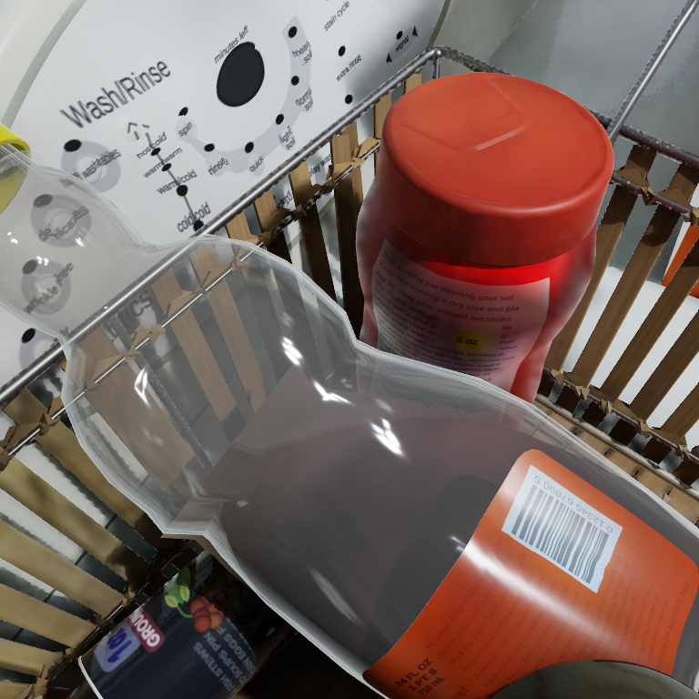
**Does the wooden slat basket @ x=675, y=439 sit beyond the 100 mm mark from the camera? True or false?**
true

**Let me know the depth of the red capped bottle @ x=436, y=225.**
It's 187 mm away.

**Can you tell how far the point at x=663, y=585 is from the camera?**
The depth is 193 mm.

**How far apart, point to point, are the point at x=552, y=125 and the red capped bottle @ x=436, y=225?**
Roughly 47 mm.

